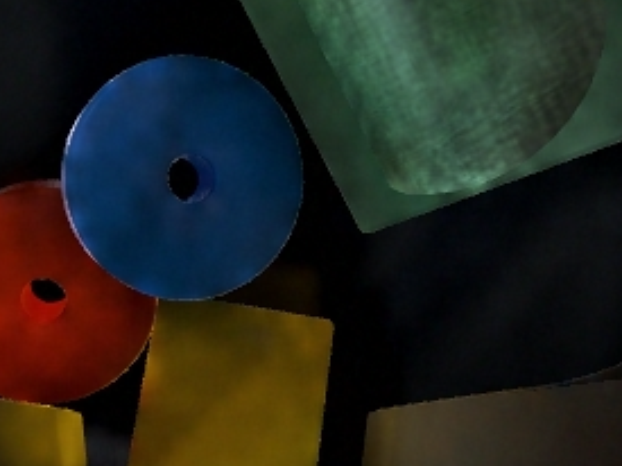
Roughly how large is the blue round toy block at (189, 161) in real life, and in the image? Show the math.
Actual span: about 3.6 cm
Edges: (128, 284), (237, 67)
Apparent span = sqrt((237 - 128)^2 + (284 - 67)^2) = 243 px
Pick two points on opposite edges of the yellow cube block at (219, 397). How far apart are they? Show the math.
Actual span: about 2.8 cm
Edges: (142, 385), (323, 414)
Apparent span = sqrt((323 - 142)^2 + (414 - 385)^2) = 183 px
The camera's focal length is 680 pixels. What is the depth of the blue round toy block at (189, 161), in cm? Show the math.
Depth = focal length * actual span / apparent span = 680 * 3.6 / 243 = 10.1 cm
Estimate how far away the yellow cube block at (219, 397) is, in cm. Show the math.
Depth = focal length * actual span / apparent span = 680 * 2.8 / 183 = 10.4 cm
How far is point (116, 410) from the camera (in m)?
0.12
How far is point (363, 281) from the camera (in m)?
0.12
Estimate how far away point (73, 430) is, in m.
0.10
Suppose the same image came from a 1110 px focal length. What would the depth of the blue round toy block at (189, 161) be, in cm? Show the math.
Depth = focal length * actual span / apparent span = 1110 * 3.6 / 243 = 16.4 cm
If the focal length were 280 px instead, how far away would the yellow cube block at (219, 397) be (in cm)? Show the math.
Depth = focal length * actual span / apparent span = 280 * 2.8 / 183 = 4.3 cm
